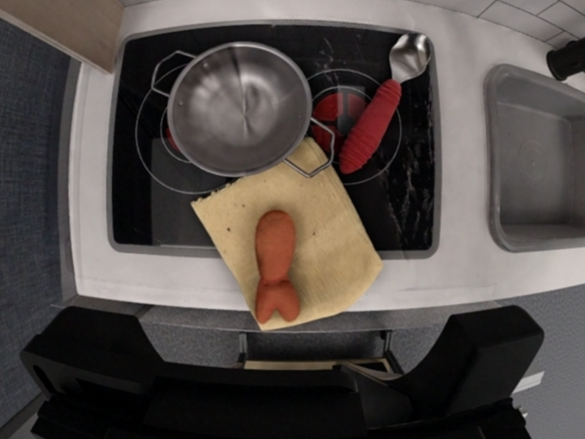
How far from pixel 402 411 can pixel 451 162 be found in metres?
0.214

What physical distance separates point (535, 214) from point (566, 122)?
149 mm

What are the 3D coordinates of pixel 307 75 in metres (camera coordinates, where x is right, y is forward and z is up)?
(0.012, 0.213, 0.111)

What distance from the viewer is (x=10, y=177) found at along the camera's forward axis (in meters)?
0.210

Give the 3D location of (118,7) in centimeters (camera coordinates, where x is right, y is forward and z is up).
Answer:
(-16.1, 19.6, 19.4)

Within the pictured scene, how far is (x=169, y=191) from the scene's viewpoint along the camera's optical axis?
0.727 feet

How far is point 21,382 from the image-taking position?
0.639ft

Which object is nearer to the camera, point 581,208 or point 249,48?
point 249,48

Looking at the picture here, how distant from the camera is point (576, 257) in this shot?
235 mm

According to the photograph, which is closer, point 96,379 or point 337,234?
point 96,379

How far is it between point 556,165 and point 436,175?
24.6 cm

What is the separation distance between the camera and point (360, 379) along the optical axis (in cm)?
10.7

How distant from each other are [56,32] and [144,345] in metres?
0.218

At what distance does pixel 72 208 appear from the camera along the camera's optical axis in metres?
0.226

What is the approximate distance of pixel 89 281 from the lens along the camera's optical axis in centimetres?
23.3

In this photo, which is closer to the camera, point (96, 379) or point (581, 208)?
point (96, 379)

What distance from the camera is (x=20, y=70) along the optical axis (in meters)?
0.196
